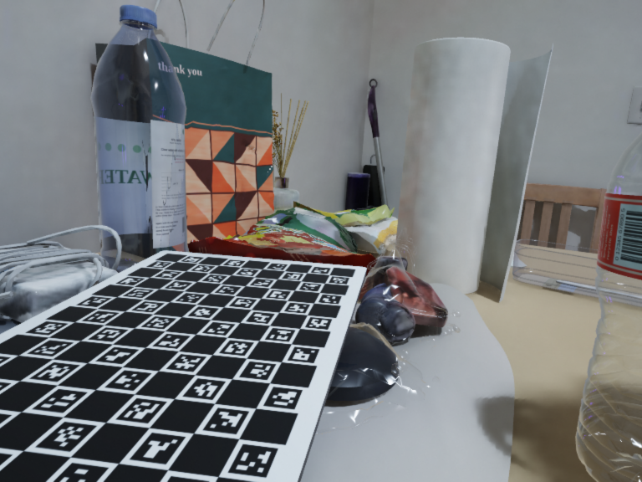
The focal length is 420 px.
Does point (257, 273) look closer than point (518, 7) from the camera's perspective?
Yes

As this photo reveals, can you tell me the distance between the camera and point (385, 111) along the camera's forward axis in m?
1.588

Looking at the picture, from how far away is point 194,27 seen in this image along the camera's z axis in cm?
73.1

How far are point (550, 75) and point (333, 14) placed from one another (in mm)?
752

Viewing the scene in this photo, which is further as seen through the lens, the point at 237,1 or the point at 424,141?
the point at 237,1

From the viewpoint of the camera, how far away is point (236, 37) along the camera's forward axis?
0.836 meters

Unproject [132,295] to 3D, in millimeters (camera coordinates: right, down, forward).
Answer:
(-137, 40, 322)

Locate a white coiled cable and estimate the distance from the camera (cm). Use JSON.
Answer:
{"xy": [34, 278], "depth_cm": 35.4}

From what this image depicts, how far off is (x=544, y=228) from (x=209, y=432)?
56.60 inches

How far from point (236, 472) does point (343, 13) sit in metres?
1.380

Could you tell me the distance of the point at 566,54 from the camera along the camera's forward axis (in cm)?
131.9

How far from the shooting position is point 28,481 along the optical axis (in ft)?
0.539

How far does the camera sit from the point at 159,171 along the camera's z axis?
412 mm

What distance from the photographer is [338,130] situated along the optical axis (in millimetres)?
1383

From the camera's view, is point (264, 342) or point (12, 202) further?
point (12, 202)

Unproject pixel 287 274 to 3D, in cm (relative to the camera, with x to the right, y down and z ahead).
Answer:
(-2.8, 2.9, 36.9)

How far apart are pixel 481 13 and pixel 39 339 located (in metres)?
1.590

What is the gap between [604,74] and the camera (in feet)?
4.210

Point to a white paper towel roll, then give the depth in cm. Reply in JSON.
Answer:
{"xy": [457, 120], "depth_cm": 43.8}
